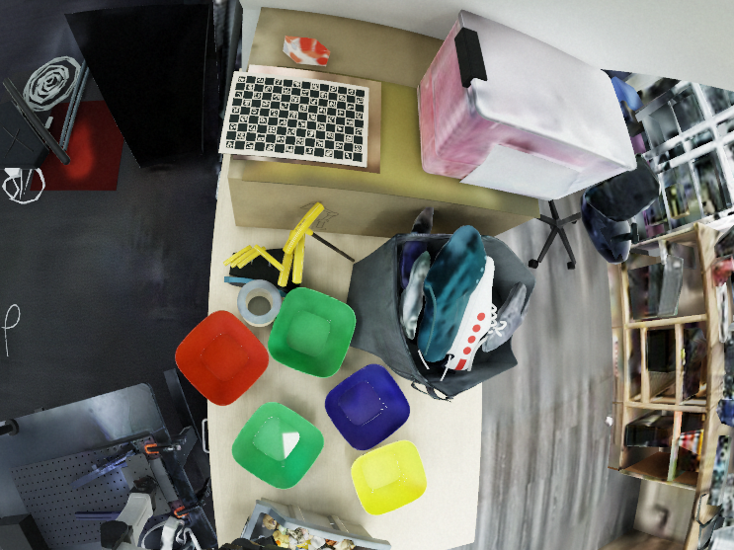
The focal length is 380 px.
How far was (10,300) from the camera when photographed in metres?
1.395

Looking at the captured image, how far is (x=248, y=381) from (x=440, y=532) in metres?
0.774

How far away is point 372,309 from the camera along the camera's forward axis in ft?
2.970

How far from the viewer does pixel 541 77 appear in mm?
598

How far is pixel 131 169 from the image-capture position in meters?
1.724

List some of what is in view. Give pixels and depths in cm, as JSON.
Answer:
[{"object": "green bowl", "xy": [283, 431], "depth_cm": 92.0}, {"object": "chequered board", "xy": [261, 98], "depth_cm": 70.0}, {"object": "cloudy tub", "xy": [529, 115], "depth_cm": 56.1}, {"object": "metal cylinder", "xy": [246, 290], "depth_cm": 81.5}]

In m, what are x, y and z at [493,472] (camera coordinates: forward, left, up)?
(2.007, -0.783, -1.215)

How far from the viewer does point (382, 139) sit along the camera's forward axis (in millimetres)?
779

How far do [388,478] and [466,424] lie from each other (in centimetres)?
29.3

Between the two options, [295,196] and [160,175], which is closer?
[295,196]

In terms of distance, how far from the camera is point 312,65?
0.772 m

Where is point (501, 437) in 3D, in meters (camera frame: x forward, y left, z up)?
(2.060, -0.828, -0.999)

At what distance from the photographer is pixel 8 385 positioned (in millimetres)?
1312

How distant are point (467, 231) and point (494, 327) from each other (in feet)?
0.826

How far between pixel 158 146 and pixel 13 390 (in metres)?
1.587

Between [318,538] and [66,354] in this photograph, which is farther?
[66,354]

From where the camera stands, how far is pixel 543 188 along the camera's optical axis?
2.657 feet

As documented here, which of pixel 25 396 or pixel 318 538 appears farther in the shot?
pixel 25 396
